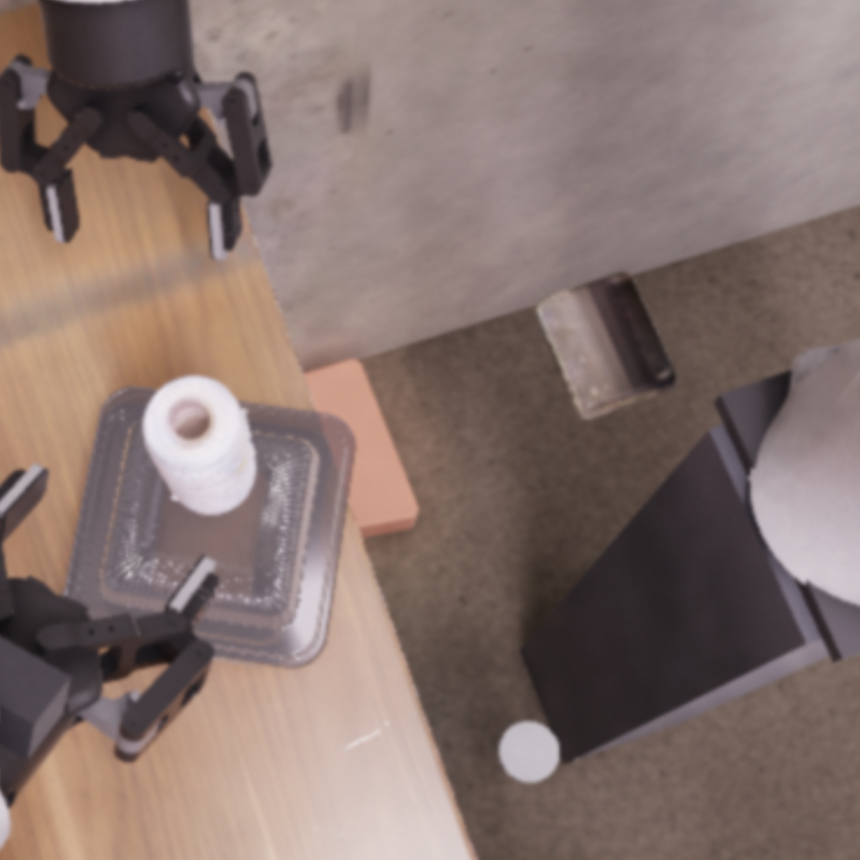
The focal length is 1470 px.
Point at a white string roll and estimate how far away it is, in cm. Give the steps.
Location: (199, 430)
Endpoints: (156, 467), (246, 422)
Size in pixels = √((246 − 156)² + (467 − 422)²) = 101 px
True size ≈ 5.0 cm
Depth = focal length × true size ÷ size in pixels = 1470 × 5.0 ÷ 101 = 72.8 cm
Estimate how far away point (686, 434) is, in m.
1.793
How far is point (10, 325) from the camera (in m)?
0.939
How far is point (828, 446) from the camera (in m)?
0.787
